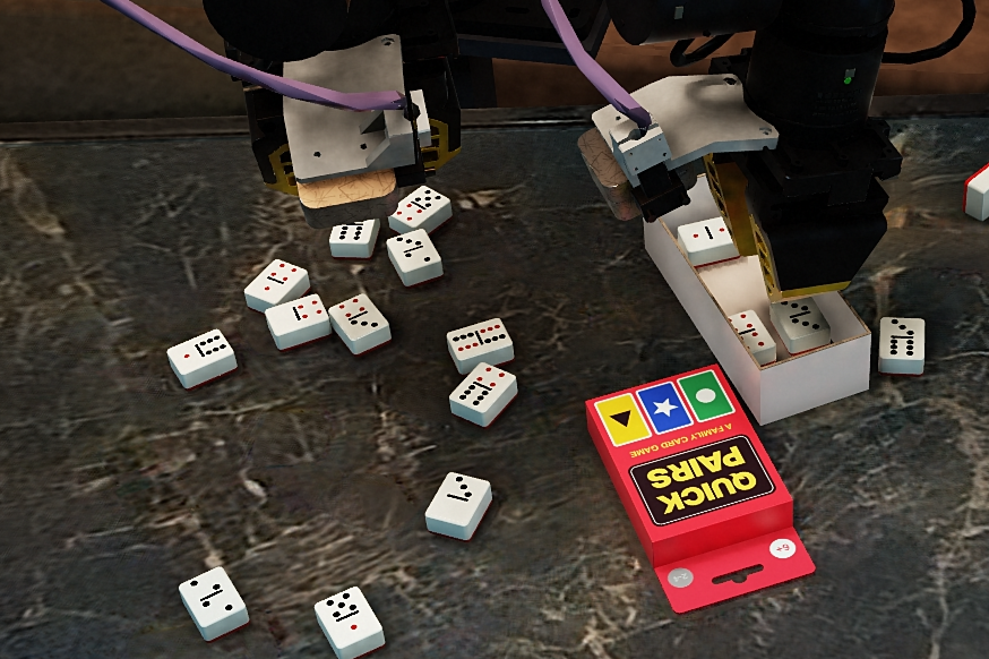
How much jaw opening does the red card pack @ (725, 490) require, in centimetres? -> 7.0 cm
